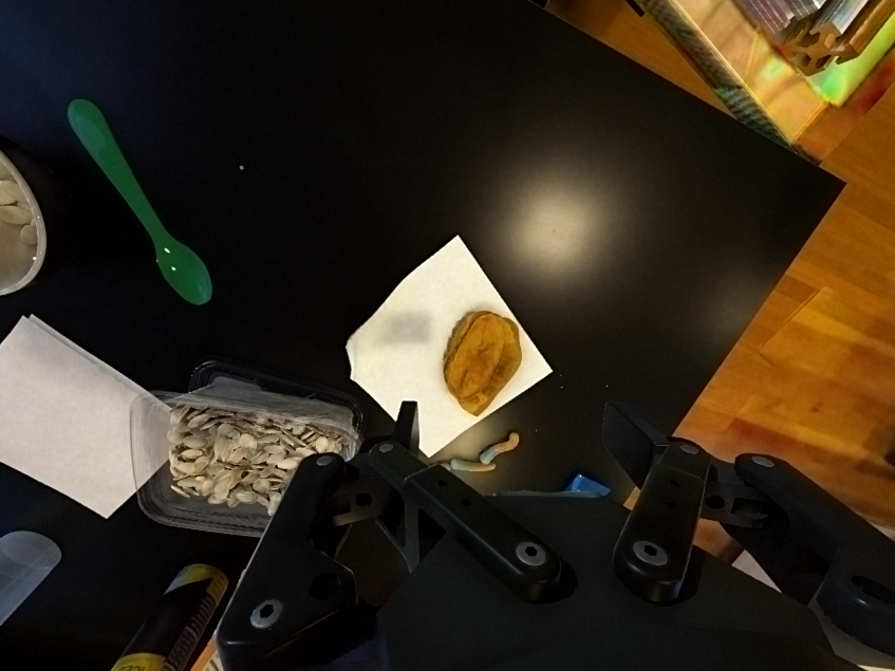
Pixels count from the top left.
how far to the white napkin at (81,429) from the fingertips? Roughly 17.0 inches.
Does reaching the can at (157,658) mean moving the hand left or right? Left, that's it.
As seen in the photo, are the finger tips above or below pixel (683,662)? The finger tips appear above pixel (683,662) in the photo.
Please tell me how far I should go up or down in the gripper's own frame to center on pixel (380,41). In the end effector's frame, the vertical correction needed to align with pixel (380,41) is 8.5 inches up.
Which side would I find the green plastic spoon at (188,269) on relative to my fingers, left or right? That's left.
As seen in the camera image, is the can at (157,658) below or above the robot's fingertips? In the camera image, the can at (157,658) is below the robot's fingertips.
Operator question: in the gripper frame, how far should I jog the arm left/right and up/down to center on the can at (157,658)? Aligning the claw with the can at (157,658) in the gripper frame takes 11.9 inches left and 11.5 inches down.
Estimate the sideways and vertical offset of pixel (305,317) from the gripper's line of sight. 6.4 inches left and 0.5 inches up in the gripper's own frame.
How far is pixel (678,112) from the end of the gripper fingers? Approximately 11.7 inches.
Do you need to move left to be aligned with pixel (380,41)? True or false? true
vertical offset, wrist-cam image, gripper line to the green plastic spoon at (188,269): 2.2 inches up relative to the gripper axis.
